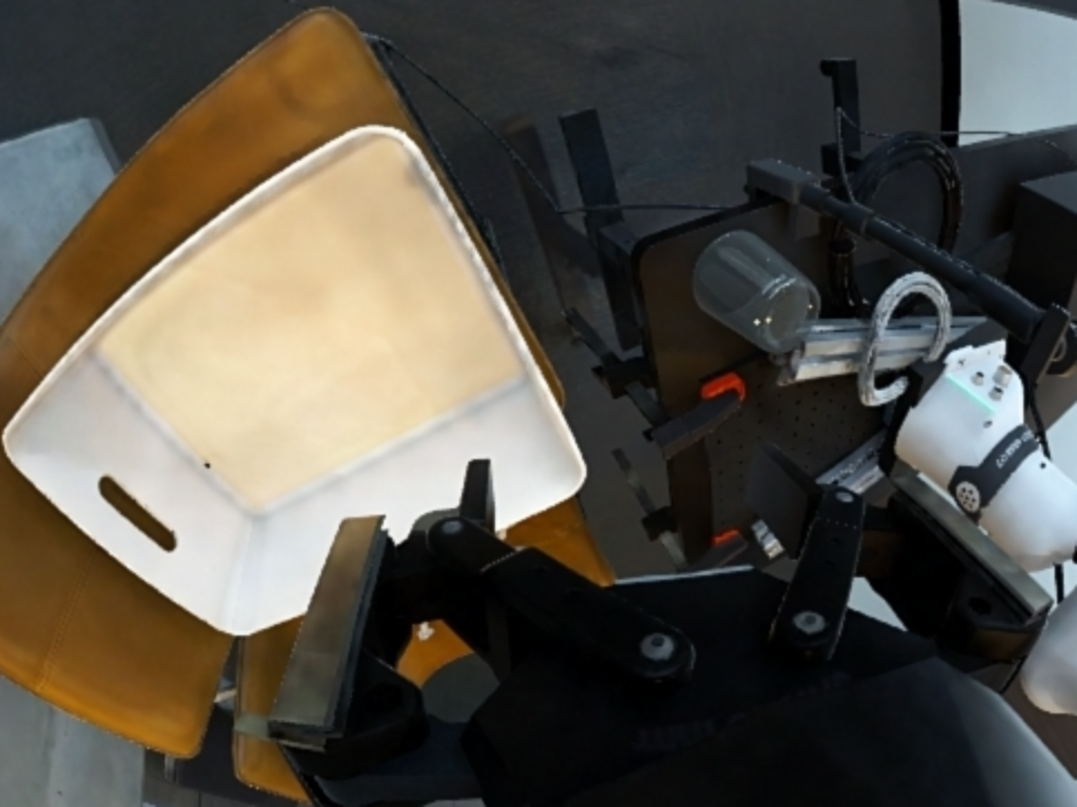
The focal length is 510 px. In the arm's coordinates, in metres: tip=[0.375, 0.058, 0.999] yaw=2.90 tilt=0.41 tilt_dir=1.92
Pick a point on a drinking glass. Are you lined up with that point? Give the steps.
Drinking glass: pixel (734, 261)
Going straight down, the gripper lands at: (417, 128)
Gap right in the image ~ 0.167 m
Gap up in the image ~ -0.011 m
Image right, in the arm's axes = (cos(yaw), sin(yaw)) = (cos(2.90), sin(2.90)) = (-0.971, 0.239)
Image up, in the arm's axes = (-sin(yaw), cos(yaw)) = (-0.239, -0.971)
Move = gap right * image right + gap up * image up = 0.167 * (-0.971, 0.239) + (-0.011) * (-0.239, -0.971) = (-0.160, 0.051) m
New position = tip + move = (0.375, 0.058) + (-0.160, 0.051) = (0.215, 0.109) m
Distance to move = sqrt((-0.160)**2 + 0.051**2) = 0.168 m
Lined up (within 0.02 m)? 0.168 >= 0.02, so no
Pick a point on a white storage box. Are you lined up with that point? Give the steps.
White storage box: pixel (201, 415)
Going straight down, the gripper lands at: (417, 128)
Gap right in the image ~ -0.291 m
Gap up in the image ~ -0.147 m
Image right, in the arm's axes = (cos(yaw), sin(yaw)) = (cos(2.90), sin(2.90)) = (-0.971, 0.239)
Image up, in the arm's axes = (-sin(yaw), cos(yaw)) = (-0.239, -0.971)
Move = gap right * image right + gap up * image up = -0.291 * (-0.971, 0.239) + (-0.147) * (-0.239, -0.971) = (0.318, 0.073) m
New position = tip + move = (0.375, 0.058) + (0.318, 0.073) = (0.693, 0.131) m
Distance to move = sqrt(0.318**2 + 0.073**2) = 0.326 m
Lined up (within 0.02 m)? 0.326 >= 0.02, so no
